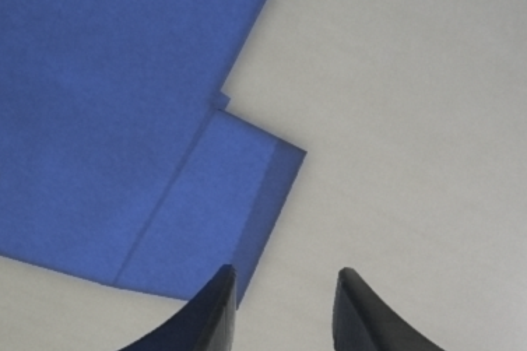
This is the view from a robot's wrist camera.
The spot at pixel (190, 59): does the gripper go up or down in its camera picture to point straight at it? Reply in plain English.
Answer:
Up.
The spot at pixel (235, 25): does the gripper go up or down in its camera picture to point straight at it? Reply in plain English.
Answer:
Up.
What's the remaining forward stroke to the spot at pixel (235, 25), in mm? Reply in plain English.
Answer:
That'd be 71mm.
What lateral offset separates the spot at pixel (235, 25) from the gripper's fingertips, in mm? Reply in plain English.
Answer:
25mm to the left or so.
